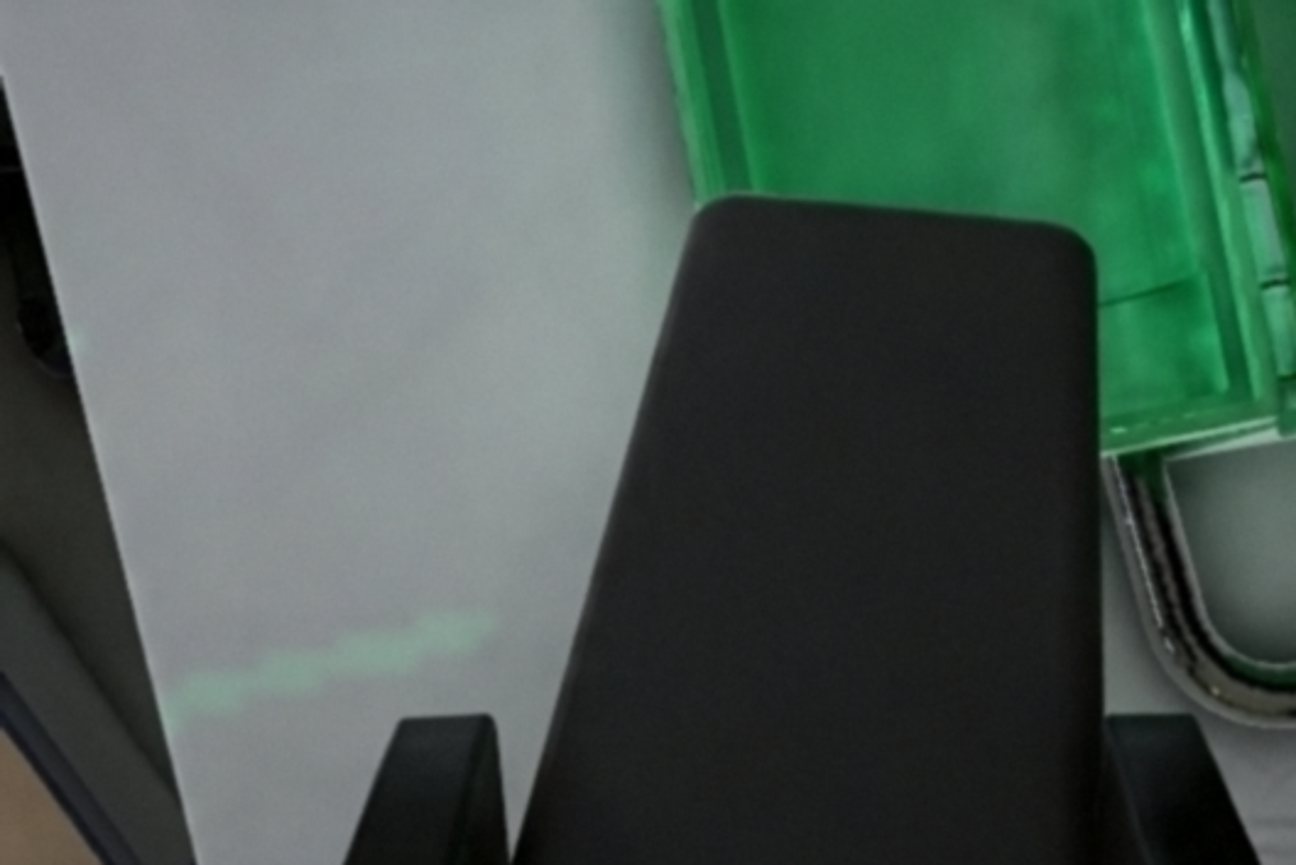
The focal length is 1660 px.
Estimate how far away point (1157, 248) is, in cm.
25.6
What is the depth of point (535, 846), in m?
0.12
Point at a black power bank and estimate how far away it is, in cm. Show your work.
Position in the image: (870, 562)
Edges: (561, 683), (1104, 683)
Span in the image = 1104 - 561 = 543 px
Physical span ≈ 4.5 cm
Distance from the camera = focal length × physical span / span in the image = 1660 × 4.5 / 543 = 13.8 cm
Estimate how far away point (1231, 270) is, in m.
0.24
